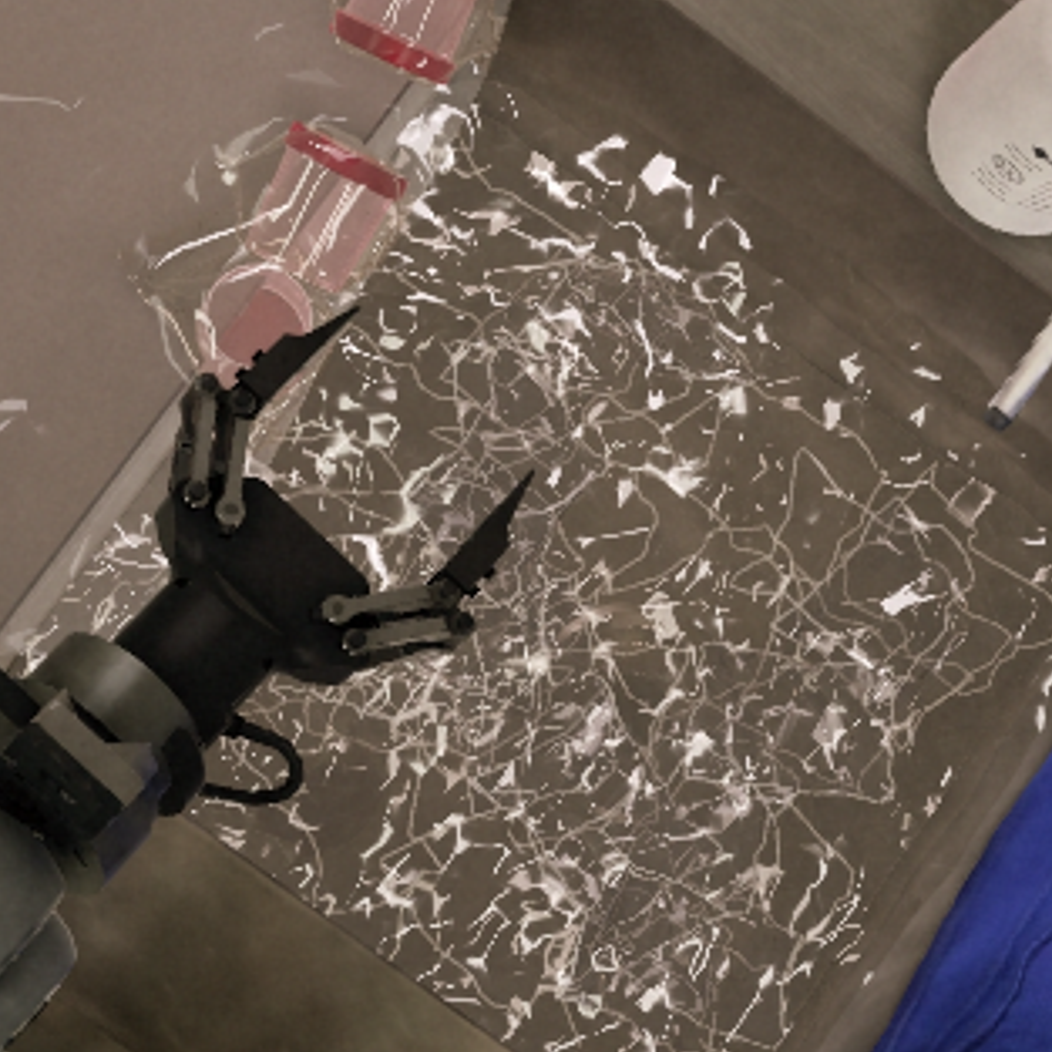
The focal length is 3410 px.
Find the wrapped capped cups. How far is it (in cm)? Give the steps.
Position in the image: (341, 263)
Edge pixels: (313, 265), (399, 238)
Size in the image = √((399 - 313)² + (265 - 238)²) = 90 px
Physical size ≈ 3.7 cm
Distance = focal length × physical size / size in the image = 3410 × 3.7 / 90 = 140.2 cm
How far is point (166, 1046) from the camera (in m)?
1.333
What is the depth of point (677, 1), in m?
1.426
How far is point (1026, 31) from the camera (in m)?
1.307
